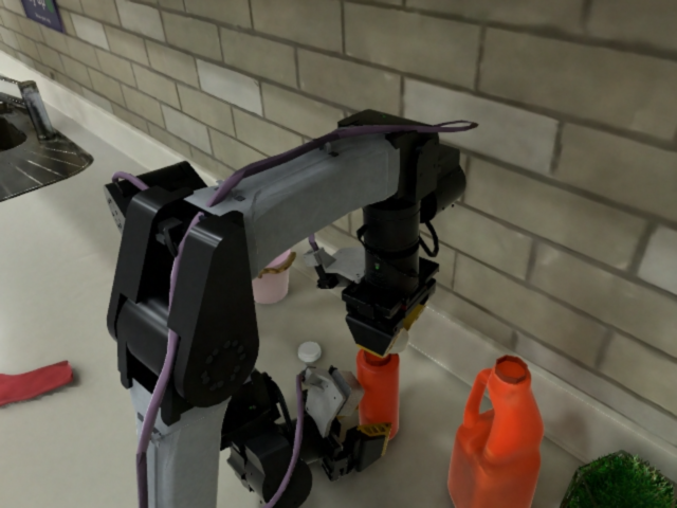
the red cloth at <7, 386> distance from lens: 32.6 in.
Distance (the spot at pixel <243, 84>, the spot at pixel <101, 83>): 29.0 in.
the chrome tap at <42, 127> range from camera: 64.4 in.
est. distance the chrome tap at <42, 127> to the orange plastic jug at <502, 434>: 64.1 in.
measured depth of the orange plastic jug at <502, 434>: 20.7 in.
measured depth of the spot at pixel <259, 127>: 38.1 in.
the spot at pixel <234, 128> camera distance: 40.9 in.
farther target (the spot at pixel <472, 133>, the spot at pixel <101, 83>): The spot at pixel <101, 83>.
